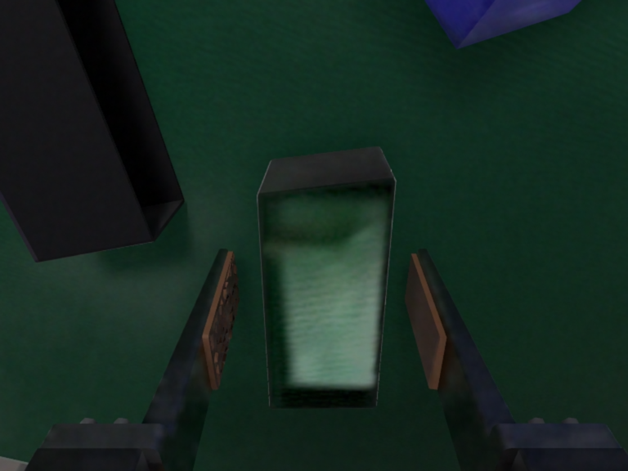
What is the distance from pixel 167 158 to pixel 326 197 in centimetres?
7.5

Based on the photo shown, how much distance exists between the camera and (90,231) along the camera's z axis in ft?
0.469

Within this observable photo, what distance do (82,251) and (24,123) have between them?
0.145 ft

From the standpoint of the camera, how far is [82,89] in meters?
0.123

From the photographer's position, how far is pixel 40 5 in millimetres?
114

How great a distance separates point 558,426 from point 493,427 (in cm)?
1.4

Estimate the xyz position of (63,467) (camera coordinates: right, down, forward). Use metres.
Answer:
(-0.053, 0.049, 0.089)

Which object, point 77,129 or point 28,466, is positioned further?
point 77,129

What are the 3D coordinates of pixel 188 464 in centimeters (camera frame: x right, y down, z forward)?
(-3.4, 6.3, 11.6)

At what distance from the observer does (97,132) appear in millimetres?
128

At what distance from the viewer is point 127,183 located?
0.135 m

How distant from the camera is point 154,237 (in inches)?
5.78

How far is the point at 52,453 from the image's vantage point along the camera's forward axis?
0.092 meters

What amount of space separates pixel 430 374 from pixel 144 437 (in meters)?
0.090

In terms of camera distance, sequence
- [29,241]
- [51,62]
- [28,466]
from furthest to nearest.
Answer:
[29,241] > [51,62] > [28,466]

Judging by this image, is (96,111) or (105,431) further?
(96,111)

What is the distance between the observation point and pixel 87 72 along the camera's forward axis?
157 mm

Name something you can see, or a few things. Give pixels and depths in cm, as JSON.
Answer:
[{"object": "black box", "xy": [332, 315], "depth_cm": 15.7}]
